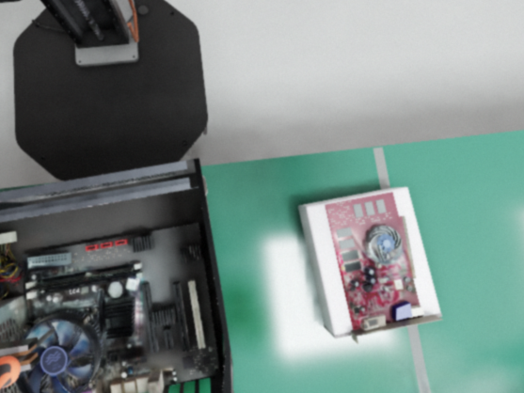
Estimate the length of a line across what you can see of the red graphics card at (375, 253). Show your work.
True span ≈ 16.8 cm
Edge pixels: (359, 198), (397, 328)
Span in the image = √((397 − 359)² + (328 − 198)²) = 135 px
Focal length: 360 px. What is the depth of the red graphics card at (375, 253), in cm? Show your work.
Depth = focal length × true span / span in the image = 360 × 16.8 / 135 = 44.8 cm
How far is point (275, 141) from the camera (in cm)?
131.2
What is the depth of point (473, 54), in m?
1.384
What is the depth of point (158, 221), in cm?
51.5
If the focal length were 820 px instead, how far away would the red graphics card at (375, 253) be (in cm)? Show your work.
Depth = focal length × true span / span in the image = 820 × 16.8 / 135 = 102.0 cm
